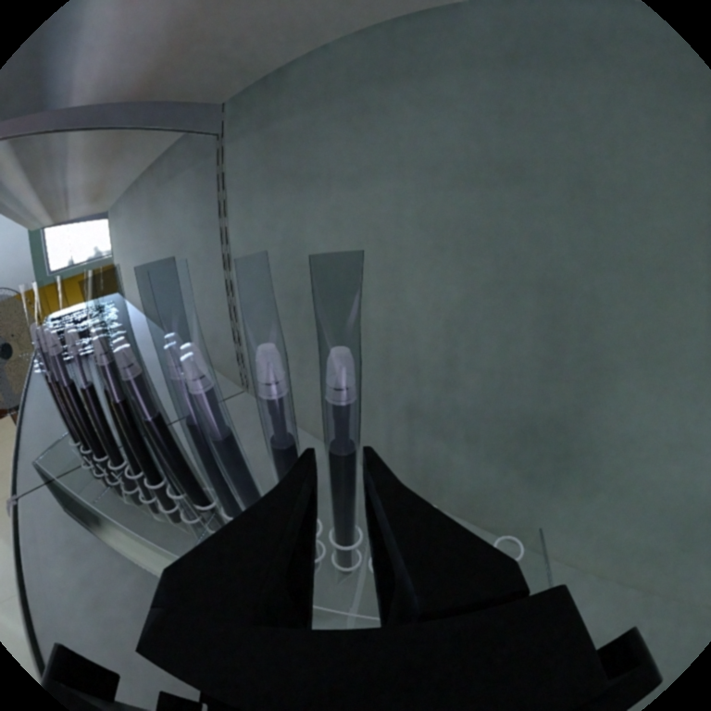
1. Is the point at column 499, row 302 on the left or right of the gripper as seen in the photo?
Right, as far as I can tell.
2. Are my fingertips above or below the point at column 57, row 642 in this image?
In the image, the fingertips are above the point at column 57, row 642.
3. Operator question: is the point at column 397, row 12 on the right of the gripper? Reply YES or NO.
YES
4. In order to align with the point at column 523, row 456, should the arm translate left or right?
That's right.
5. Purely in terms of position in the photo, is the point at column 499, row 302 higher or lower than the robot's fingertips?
In the photo, the point at column 499, row 302 appears higher than the robot's fingertips.
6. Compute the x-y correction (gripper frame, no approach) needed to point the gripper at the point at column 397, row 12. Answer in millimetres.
Go 29 millimetres to the right and 198 millimetres up.
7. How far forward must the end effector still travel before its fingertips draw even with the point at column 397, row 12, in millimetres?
That'd be 55 millimetres.
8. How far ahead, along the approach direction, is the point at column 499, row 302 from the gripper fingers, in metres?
0.030 metres or so.
